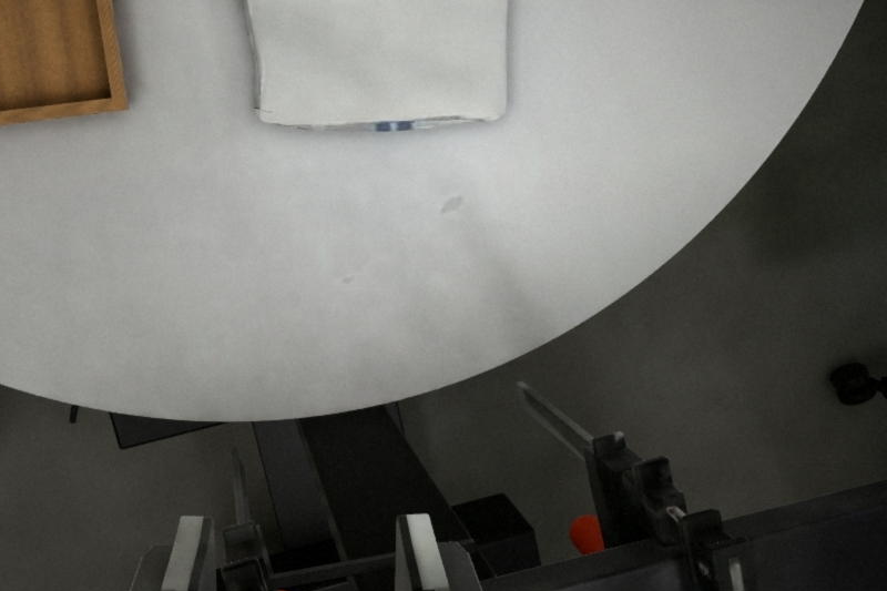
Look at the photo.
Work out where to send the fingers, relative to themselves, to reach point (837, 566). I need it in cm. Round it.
25 centimetres to the right, 13 centimetres down and 26 centimetres forward
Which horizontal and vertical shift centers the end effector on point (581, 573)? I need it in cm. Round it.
13 centimetres to the right and 13 centimetres down
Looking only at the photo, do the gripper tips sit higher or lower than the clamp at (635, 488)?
lower
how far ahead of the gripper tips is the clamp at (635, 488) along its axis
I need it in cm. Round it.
about 28 centimetres
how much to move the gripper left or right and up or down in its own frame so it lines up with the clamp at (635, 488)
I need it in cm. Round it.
16 centimetres to the right and 10 centimetres down
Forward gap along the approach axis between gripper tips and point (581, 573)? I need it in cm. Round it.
about 25 centimetres
